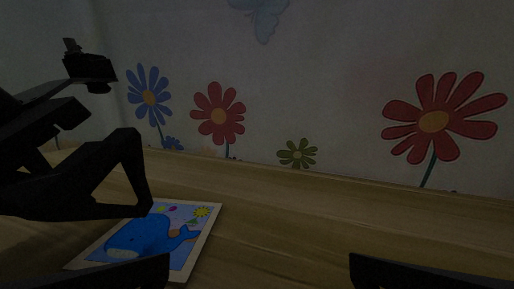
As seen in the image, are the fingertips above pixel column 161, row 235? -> No.
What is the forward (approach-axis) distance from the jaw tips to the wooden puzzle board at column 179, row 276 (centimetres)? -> About 5 centimetres.
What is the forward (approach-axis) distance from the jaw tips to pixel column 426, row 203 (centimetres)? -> About 18 centimetres.
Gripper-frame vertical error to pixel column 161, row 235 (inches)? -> 1 inch down.
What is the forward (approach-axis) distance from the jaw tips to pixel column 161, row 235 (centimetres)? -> About 9 centimetres.
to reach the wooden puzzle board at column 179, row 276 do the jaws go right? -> No.
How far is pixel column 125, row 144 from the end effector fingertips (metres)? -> About 0.12 metres.
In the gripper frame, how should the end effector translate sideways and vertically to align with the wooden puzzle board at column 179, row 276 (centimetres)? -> 7 centimetres to the left and 4 centimetres down.
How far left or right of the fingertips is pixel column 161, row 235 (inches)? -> 4 inches to the left.
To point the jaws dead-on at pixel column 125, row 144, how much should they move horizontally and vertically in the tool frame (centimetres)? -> 9 centimetres to the left and 7 centimetres up.
